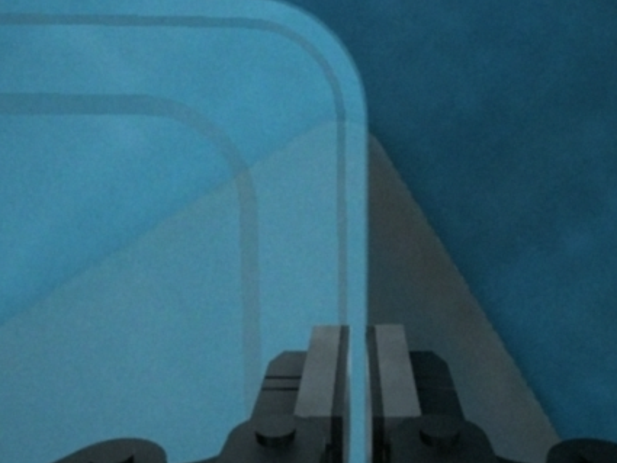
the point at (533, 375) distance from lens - 19.3 centimeters
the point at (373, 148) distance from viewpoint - 17.7 centimeters
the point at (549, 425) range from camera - 19.3 centimeters
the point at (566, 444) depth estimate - 8.4 centimeters
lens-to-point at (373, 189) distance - 17.9 centimeters
